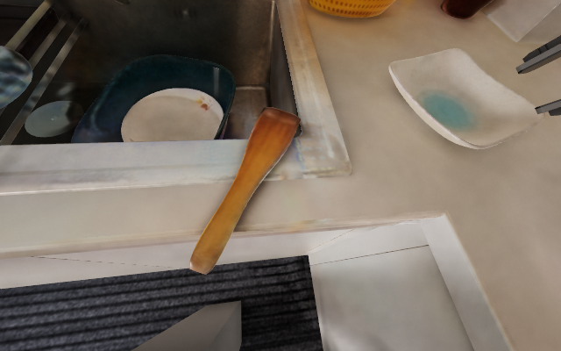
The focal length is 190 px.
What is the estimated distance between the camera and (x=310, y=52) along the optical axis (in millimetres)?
321

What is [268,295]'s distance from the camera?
0.848 m

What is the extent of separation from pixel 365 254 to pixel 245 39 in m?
0.554

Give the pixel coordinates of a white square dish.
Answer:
(442, 86)

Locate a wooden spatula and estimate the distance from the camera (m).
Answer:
[248,178], 0.193 m

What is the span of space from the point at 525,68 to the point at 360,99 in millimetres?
153

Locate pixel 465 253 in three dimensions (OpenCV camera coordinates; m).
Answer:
(0.186, 0.078, 0.193)

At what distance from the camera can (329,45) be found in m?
0.341

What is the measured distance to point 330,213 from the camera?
0.198m

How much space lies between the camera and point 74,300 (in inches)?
30.55

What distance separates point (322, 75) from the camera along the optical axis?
0.967 ft

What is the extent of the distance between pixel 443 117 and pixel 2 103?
600mm

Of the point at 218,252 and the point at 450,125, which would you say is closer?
the point at 218,252

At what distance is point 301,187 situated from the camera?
209 mm

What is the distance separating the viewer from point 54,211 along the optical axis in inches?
6.84

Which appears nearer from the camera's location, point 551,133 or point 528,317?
point 528,317

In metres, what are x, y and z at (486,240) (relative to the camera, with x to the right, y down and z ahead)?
(0.216, 0.068, 0.201)

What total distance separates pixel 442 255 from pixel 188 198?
0.282 meters
